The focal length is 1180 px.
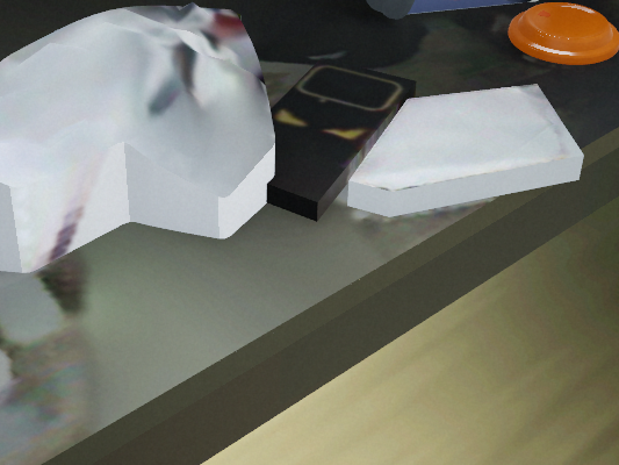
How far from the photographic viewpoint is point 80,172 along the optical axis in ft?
2.257

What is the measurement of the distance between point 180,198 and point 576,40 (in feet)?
1.235

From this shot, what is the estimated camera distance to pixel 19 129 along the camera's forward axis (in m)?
0.680

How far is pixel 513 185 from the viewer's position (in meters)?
0.773

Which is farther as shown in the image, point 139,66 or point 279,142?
point 279,142

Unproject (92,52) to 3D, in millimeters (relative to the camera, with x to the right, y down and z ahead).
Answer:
(-130, -107, 706)

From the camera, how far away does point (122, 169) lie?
71.2cm

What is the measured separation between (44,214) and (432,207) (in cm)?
24.5

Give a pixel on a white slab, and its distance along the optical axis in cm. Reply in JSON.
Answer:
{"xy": [459, 163], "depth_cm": 76.7}

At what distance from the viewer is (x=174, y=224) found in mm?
728

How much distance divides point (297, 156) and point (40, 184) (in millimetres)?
181

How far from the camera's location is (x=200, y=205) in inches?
28.11

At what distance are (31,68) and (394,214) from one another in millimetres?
240

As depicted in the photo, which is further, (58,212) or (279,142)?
(279,142)

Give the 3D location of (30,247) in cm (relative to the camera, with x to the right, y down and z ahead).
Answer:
(-16.1, 0.8, 68.4)

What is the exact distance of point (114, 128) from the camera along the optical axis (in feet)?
2.300

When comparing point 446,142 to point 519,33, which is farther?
point 519,33

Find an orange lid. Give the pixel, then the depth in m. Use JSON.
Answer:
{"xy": [535, 36], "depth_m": 0.931}

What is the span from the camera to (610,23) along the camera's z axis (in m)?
0.964
